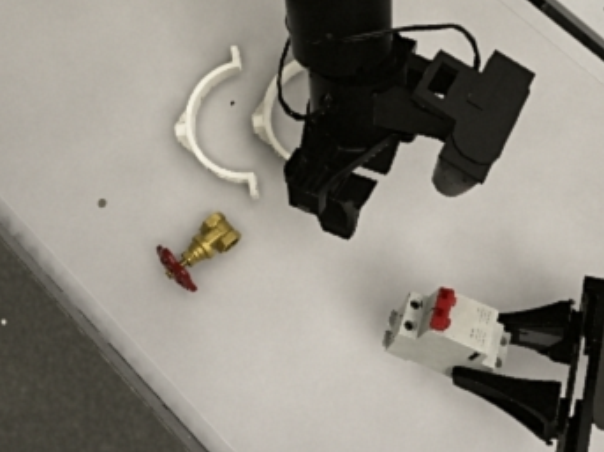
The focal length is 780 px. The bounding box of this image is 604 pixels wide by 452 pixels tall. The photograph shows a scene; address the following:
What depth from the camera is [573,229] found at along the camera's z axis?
70.7cm

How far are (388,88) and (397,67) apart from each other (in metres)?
0.015

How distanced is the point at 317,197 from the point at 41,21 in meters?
0.477

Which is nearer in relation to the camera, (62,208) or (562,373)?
(562,373)

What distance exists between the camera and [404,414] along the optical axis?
27.28 inches

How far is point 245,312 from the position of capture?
71.6 centimetres

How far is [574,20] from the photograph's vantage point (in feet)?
2.473

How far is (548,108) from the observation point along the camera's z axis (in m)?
0.726

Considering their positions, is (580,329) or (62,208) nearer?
(580,329)

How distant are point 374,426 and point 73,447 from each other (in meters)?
0.252

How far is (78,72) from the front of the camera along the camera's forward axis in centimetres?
76.4

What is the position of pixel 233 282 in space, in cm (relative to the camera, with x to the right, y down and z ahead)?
(-6.3, 5.1, 72.1)

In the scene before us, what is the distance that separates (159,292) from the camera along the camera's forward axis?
2.376 feet

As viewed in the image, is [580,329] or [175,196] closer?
[580,329]

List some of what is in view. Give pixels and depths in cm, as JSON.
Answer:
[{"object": "brass gate valve", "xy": [222, 229], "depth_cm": 70.4}, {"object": "white circuit breaker", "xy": [423, 335], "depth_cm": 53.1}, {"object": "white pipe clamp", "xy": [203, 87], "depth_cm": 73.3}]

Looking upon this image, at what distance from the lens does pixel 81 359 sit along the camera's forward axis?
624 millimetres

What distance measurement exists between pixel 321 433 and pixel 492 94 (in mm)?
377

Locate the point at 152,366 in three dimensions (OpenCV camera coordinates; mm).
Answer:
(-135, 126, 714)
